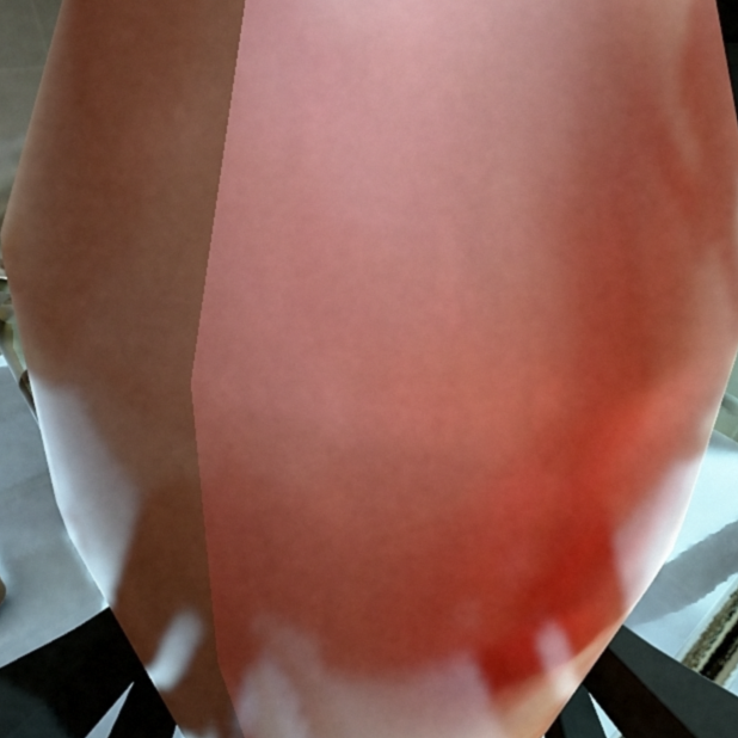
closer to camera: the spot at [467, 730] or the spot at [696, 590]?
The spot at [467, 730]

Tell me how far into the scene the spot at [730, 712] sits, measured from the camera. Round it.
About 6 cm

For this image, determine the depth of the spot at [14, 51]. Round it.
About 23 cm

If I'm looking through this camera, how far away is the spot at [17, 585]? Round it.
About 26 cm

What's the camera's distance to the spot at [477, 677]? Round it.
About 4 cm

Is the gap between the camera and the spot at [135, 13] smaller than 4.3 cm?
Yes

